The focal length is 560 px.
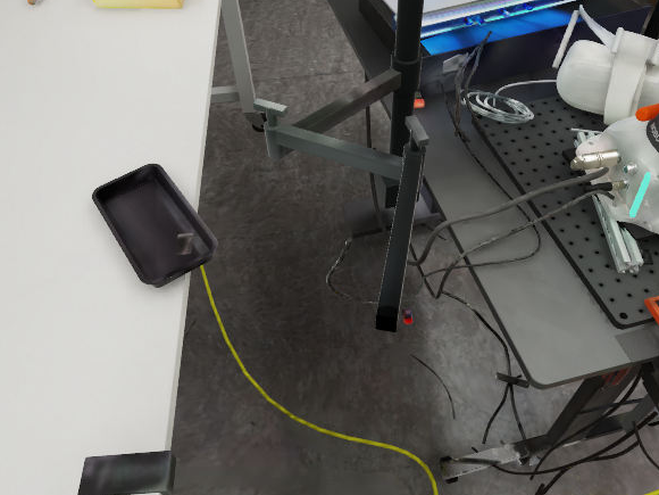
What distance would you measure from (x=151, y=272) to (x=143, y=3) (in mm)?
800

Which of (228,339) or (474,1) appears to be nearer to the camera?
(474,1)

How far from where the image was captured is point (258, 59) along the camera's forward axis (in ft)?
8.326

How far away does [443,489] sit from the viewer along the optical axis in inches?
52.80

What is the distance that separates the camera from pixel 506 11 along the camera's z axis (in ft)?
3.349

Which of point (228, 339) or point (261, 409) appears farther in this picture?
point (228, 339)

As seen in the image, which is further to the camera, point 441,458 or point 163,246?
point 441,458

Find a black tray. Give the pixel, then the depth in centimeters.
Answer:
[139,195], 90.2 centimeters

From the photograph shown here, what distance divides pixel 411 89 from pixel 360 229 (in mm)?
975

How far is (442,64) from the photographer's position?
1.013 metres

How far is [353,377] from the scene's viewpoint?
5.027ft

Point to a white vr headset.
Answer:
(631, 65)

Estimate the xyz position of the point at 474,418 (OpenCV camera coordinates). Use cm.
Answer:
(37.2, 43.8, 144.7)

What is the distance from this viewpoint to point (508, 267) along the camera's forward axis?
2.635 feet

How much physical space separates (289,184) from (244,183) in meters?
0.165

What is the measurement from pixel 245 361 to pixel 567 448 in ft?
2.824

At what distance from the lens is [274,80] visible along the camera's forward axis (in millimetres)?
2430

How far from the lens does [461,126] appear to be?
100.3 centimetres

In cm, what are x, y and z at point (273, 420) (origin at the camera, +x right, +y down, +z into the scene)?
(-14.8, 45.4, 146.6)
